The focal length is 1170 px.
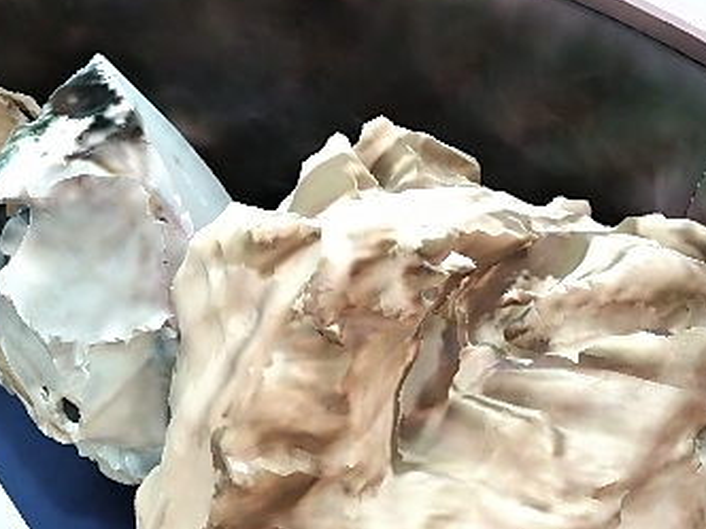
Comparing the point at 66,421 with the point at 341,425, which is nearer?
the point at 341,425

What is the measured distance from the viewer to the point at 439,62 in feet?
0.532

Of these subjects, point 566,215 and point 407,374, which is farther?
point 566,215

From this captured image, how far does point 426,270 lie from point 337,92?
0.064 meters

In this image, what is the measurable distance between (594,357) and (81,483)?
3.35 inches

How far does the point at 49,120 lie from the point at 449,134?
0.187 feet

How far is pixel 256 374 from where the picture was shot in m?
0.126

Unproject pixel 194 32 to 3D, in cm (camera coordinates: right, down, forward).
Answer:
(-2.4, -3.5, 17.6)

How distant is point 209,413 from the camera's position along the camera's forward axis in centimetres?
13.1

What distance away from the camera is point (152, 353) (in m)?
0.142

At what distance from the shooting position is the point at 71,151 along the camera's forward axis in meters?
0.149

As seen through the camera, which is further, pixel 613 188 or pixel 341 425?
pixel 613 188

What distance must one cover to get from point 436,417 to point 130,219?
1.70 inches

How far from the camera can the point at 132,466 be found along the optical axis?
0.496 ft

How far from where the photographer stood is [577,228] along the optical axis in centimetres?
14.8

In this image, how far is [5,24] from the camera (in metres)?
0.178

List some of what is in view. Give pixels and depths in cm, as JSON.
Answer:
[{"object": "crumpled paper trash", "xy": [451, 491], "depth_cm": 12.6}, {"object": "crumpled white packaging", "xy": [75, 228], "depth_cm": 14.0}]

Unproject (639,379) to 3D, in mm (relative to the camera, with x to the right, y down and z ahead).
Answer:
(31, 12, 129)
